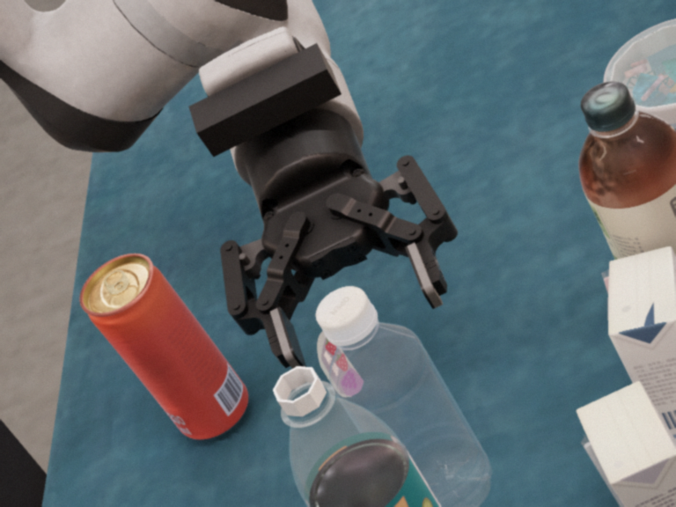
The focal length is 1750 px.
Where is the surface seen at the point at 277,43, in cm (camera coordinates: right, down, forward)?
(-3.7, -13.1, 108.9)

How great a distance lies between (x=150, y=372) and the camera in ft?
3.943

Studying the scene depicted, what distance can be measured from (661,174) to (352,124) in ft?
0.728

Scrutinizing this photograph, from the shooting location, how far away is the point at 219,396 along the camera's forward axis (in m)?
1.232

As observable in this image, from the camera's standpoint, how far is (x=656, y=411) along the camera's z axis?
0.989 meters

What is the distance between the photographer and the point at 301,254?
1.085m

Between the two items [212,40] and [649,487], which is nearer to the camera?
[649,487]

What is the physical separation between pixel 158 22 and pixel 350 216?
7.02 inches

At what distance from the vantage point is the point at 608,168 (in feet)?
3.371

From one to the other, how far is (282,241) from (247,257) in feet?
0.093

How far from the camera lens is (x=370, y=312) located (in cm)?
101.6

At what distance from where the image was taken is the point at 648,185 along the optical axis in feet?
3.361

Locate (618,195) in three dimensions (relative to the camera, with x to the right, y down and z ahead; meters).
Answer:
(0.165, -0.034, 1.031)

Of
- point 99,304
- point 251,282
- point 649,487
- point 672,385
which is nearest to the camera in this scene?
point 649,487

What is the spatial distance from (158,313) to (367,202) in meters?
0.179

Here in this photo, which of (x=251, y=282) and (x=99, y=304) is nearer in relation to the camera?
(x=251, y=282)

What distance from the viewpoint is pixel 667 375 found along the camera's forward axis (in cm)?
103.4

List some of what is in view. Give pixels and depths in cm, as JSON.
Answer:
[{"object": "soda bottle", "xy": [363, 447], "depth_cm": 90.7}, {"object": "orange can", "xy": [202, 373], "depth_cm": 121.6}]
